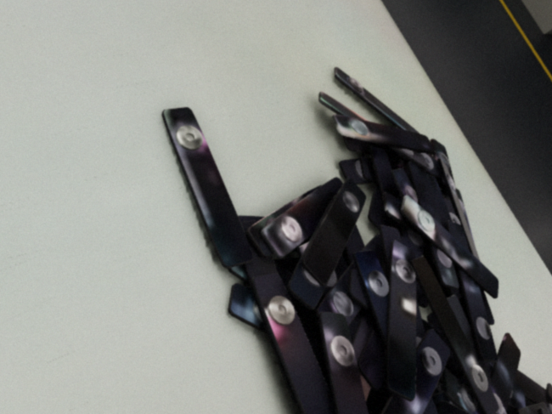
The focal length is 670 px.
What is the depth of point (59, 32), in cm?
34.3
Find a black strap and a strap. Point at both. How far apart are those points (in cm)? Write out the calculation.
Black strap: pixel (305, 375), depth ~ 31.6 cm
Strap: pixel (226, 217), depth ~ 34.5 cm
Difference in the image plane ~ 8.1 cm
Depth difference = 34.5 - 31.6 = 2.9 cm
Distance = sqrt(difference in the image plane**2 + depth difference**2) = sqrt(8.1**2 + 2.9**2) = 8.6 cm
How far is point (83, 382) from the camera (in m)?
0.258
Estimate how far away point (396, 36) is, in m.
0.646
